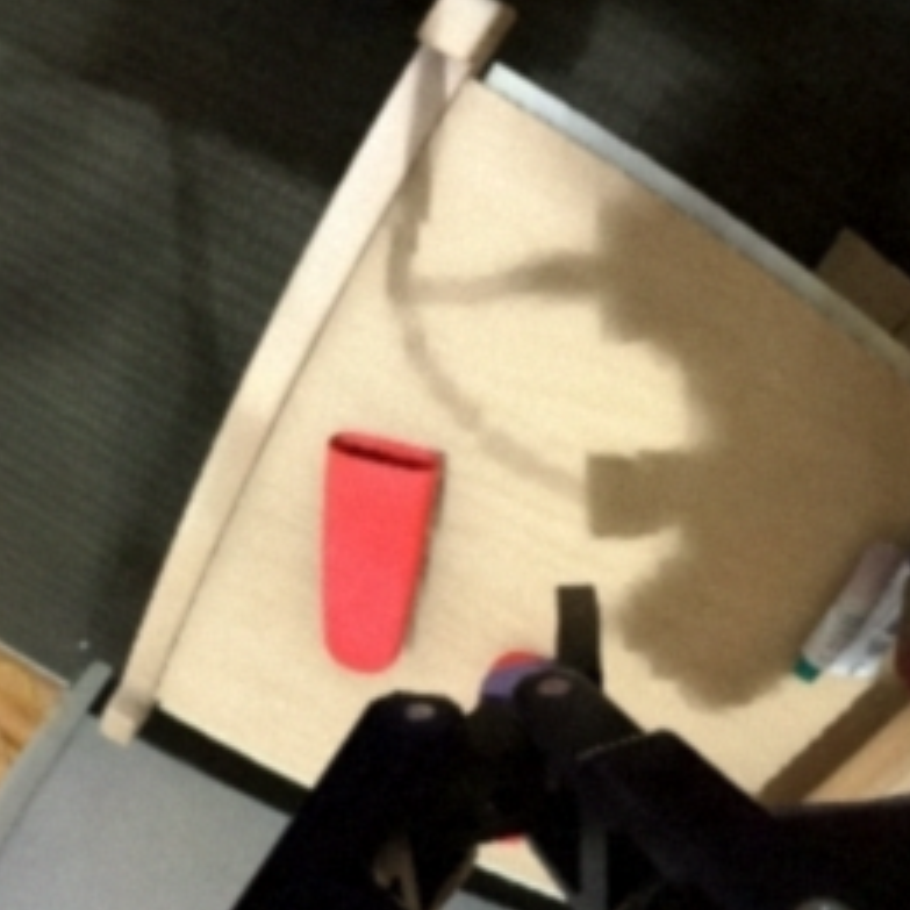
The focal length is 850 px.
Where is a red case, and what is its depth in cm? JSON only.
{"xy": [360, 632], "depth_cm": 33.6}
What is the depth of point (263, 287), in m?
0.99
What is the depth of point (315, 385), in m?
0.31
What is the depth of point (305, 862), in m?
0.08
